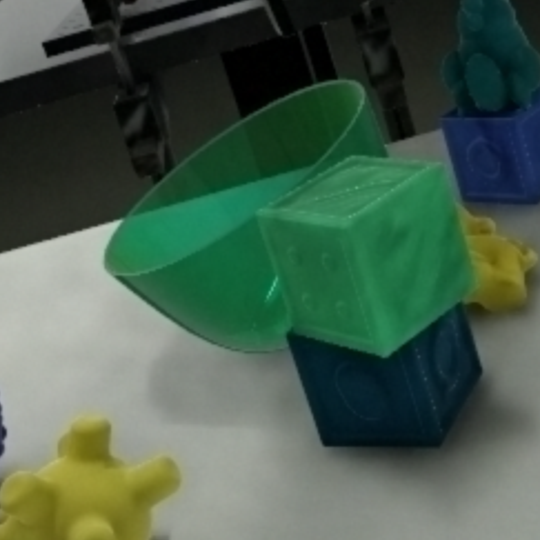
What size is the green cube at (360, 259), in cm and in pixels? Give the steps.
Physical size ≈ 7.4 cm
Edge pixels: (280, 286), (461, 225)
Size in the image = √((461 - 280)² + (286 - 225)²) = 191 px
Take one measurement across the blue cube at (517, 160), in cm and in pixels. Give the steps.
Physical size ≈ 5.5 cm
Edge pixels: (504, 113), (529, 204)
Size in the image = √((529 - 504)² + (204 - 113)²) = 94 px
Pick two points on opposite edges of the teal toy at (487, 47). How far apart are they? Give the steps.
Physical size ≈ 4.8 cm
Edge pixels: (446, 53), (528, 42)
Size in the image = √((528 - 446)² + (53 - 42)²) = 83 px
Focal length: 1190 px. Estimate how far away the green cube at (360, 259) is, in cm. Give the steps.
Distance = focal length × physical size / size in the image = 1190 × 7.4 / 191 = 46.1 cm
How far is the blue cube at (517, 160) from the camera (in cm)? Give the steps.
Distance = focal length × physical size / size in the image = 1190 × 5.5 / 94 = 69.6 cm
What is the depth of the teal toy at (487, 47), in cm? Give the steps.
Distance = focal length × physical size / size in the image = 1190 × 4.8 / 83 = 68.8 cm
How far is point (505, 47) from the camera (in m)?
0.664
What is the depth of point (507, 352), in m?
0.524
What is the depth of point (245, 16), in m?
0.868
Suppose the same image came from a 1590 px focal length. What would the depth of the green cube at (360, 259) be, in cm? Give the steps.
Distance = focal length × physical size / size in the image = 1590 × 7.4 / 191 = 61.6 cm
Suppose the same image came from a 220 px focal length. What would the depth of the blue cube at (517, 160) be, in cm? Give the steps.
Distance = focal length × physical size / size in the image = 220 × 5.5 / 94 = 12.9 cm
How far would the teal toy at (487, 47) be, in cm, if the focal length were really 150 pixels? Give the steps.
Distance = focal length × physical size / size in the image = 150 × 4.8 / 83 = 8.7 cm
